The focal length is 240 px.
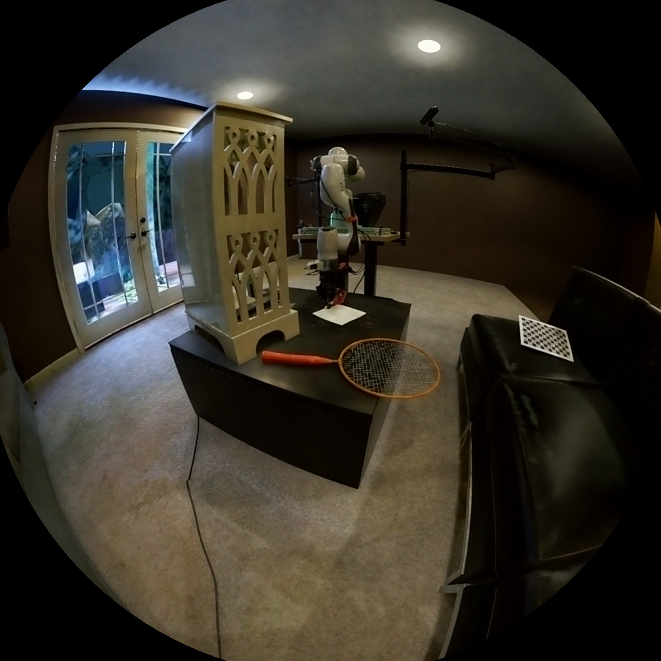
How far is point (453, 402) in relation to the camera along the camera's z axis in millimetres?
1060

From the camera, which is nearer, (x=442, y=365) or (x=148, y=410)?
(x=148, y=410)

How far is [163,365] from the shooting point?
4.237 ft

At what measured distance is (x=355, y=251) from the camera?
985 mm

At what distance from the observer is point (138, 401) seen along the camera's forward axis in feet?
3.197

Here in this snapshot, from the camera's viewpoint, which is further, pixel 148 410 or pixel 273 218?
pixel 148 410

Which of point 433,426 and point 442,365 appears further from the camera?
point 442,365

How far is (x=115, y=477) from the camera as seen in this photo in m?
0.554

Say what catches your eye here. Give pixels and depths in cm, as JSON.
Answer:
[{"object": "white paper", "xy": [341, 313], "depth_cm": 102.6}, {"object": "orange badminton racket", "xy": [270, 358], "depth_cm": 66.1}]

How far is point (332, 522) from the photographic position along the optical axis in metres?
0.573

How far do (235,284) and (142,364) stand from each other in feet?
4.246

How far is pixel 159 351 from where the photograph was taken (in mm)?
1440

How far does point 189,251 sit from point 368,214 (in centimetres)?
115.7

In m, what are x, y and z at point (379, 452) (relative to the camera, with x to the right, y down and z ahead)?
(0.191, 0.472, 0.831)

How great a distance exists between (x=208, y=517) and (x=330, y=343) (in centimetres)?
74.3

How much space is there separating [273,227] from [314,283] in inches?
92.58

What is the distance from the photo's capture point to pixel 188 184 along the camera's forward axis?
53.8cm

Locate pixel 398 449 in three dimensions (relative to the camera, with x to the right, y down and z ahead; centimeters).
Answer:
(27.1, 46.9, 83.9)
